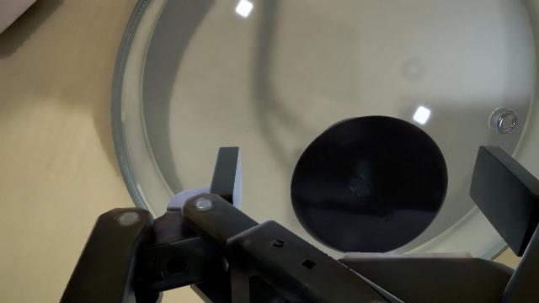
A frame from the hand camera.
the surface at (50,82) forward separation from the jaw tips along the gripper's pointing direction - 5.2 centimeters.
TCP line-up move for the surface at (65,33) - 12.7 centimeters to the left, 3.8 centimeters up.
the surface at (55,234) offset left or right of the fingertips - 15.5 centimeters to the left.
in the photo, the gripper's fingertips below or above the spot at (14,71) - Below.
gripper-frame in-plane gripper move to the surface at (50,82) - 13.9 centimeters to the left, 1.5 centimeters up.
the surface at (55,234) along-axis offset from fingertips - 5.1 centimeters.
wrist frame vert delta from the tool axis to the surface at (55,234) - 7.5 centimeters down.
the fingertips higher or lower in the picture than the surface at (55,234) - Higher.
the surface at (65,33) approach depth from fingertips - 5.2 centimeters.
